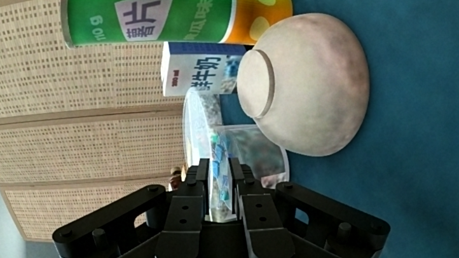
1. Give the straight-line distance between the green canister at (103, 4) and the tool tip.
Something like 0.148 meters.
